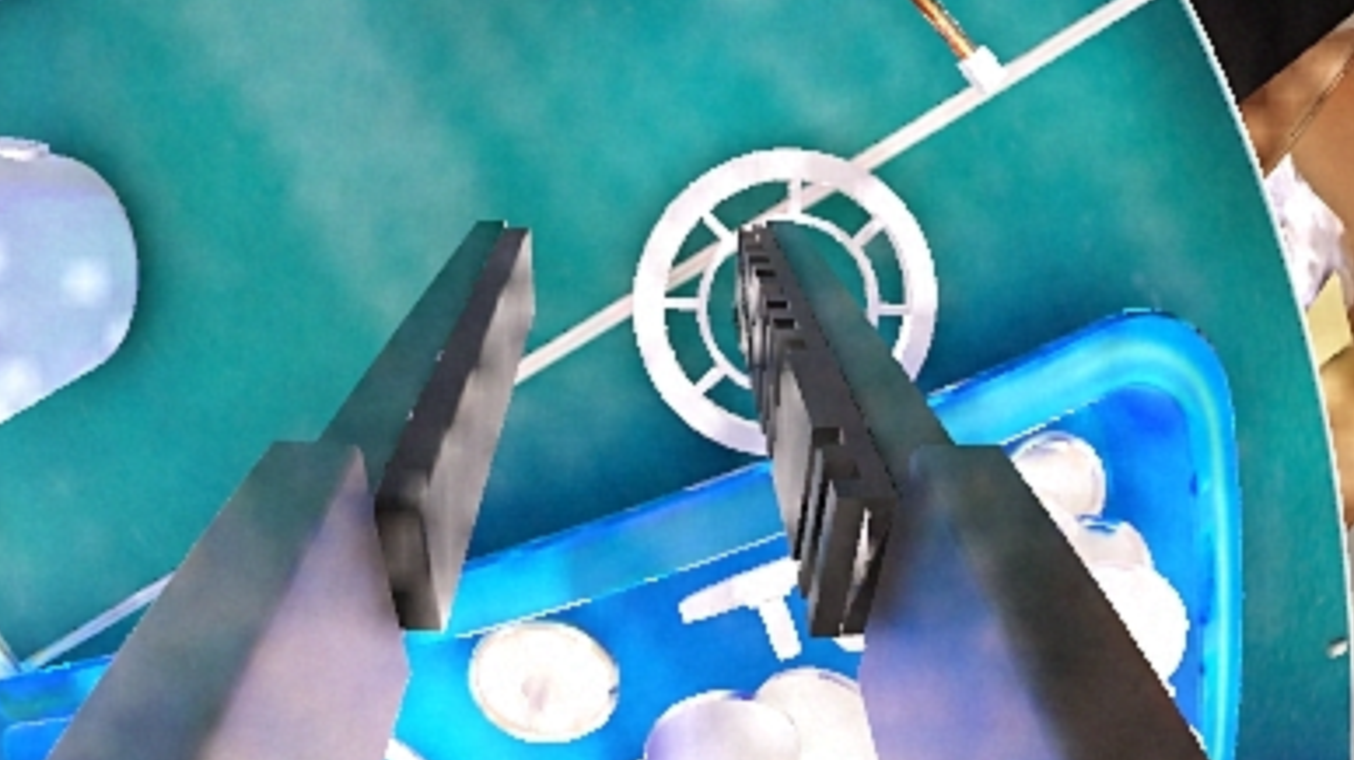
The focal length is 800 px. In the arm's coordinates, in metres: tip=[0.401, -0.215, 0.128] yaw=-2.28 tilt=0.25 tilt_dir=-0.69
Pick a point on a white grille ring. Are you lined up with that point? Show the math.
White grille ring: pixel (701, 190)
Spot straight below the gripper: (637, 239)
Error right in the picture ≈ 0.011 m
Error up in the picture ≈ 0.010 m
Picture right, in the arm's axes = (cos(yaw), sin(yaw)) = (cos(-2.28), sin(-2.28)) = (-0.651, -0.759)
Picture up, in the arm's axes = (-sin(yaw), cos(yaw)) = (0.759, -0.651)
Move = error right · picture right + error up · picture up = 0.011 · (-0.651, -0.759) + 0.010 · (0.759, -0.651) = (0.000, -0.015) m
Goal = tip + move = (0.401, -0.215) + (0.000, -0.015) = (0.401, -0.230) m
Distance to move = √(0.000² + (-0.015)²) = 0.015 m
Lined up (within 0.02 m)? 0.015 < 0.02, so yes
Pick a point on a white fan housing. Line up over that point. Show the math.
White fan housing: pixel (36, 285)
Spot straight below the gripper: (637, 239)
Error right in the picture ≈ -0.104 m
Error up in the picture ≈ -0.003 m
Picture right, in the arm's axes = (cos(yaw), sin(yaw)) = (cos(-2.28), sin(-2.28)) = (-0.651, -0.759)
Picture up, in the arm's axes = (-sin(yaw), cos(yaw)) = (0.759, -0.651)
Move = error right · picture right + error up · picture up = -0.104 · (-0.651, -0.759) + (-0.003) · (0.759, -0.651) = (0.065, 0.081) m
Goal = tip + move = (0.401, -0.215) + (0.065, 0.081) = (0.466, -0.134) m
Distance to move = √(0.065² + 0.081²) = 0.104 m
Lined up before the move (within 0.02 m)? 0.104 ≥ 0.02, so no
